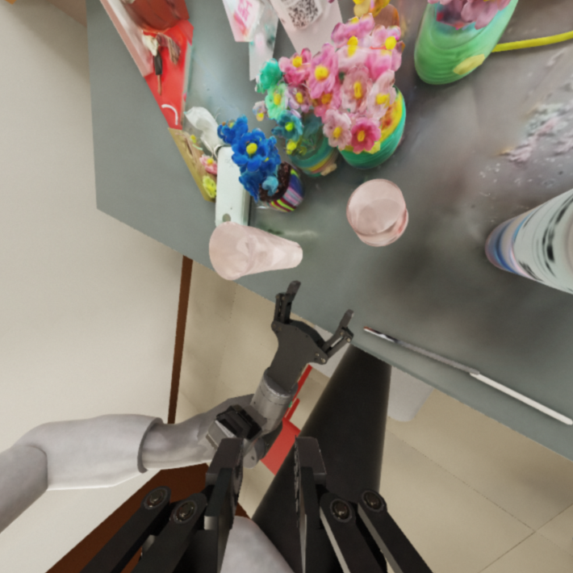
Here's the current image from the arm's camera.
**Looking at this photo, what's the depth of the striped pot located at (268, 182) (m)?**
0.263 meters

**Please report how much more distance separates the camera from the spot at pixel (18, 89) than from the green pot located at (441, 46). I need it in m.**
0.557 meters

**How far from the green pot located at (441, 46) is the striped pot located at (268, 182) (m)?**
0.217 meters

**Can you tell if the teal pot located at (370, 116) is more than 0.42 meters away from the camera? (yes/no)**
no

